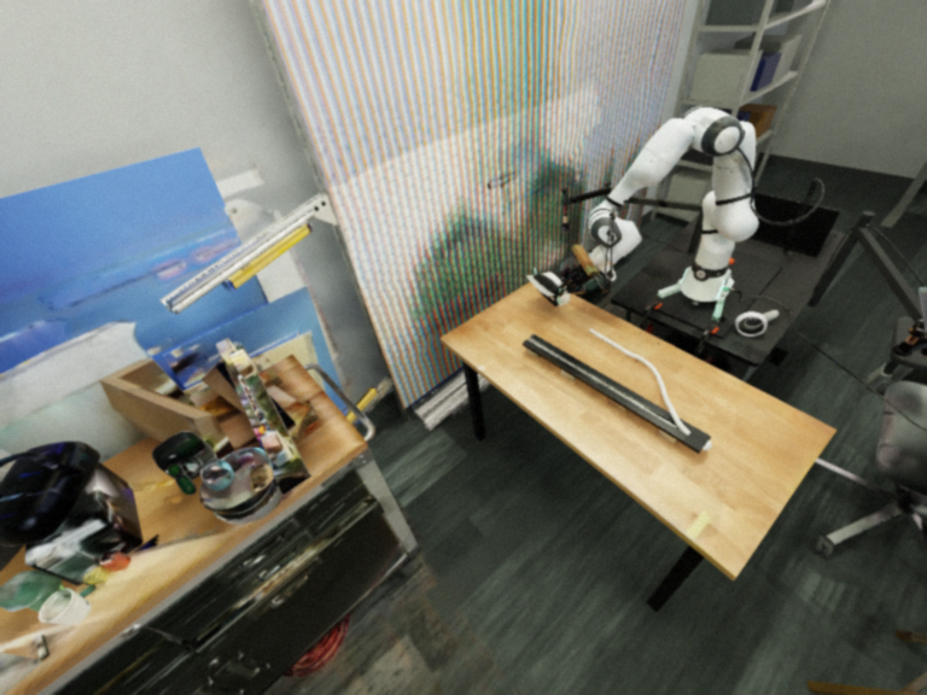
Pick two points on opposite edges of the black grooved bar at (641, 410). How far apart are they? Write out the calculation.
Physical size ≈ 67.8 cm
Endpoints: (522, 341), (708, 449)
Apparent size = √((708 − 522)² + (449 − 341)²) = 215 px
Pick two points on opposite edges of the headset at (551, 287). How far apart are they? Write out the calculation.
Physical size ≈ 20.3 cm
Endpoints: (533, 269), (567, 303)
Apparent size = √((567 − 533)² + (303 − 269)²) = 48 px
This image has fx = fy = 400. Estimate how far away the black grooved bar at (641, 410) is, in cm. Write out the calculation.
Distance from the camera = focal length × physical size / apparent size = 400 × 67.8 / 215 = 126.1 cm
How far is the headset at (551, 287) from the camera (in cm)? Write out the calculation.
Distance from the camera = focal length × physical size / apparent size = 400 × 20.3 / 48 = 169.2 cm
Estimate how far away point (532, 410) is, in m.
1.36
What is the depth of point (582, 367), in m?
1.40
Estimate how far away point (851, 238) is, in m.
1.42
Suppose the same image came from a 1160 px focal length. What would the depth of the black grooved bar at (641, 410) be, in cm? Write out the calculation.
Distance from the camera = focal length × physical size / apparent size = 1160 × 67.8 / 215 = 365.8 cm
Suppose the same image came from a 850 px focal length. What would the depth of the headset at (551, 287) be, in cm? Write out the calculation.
Distance from the camera = focal length × physical size / apparent size = 850 × 20.3 / 48 = 359.5 cm
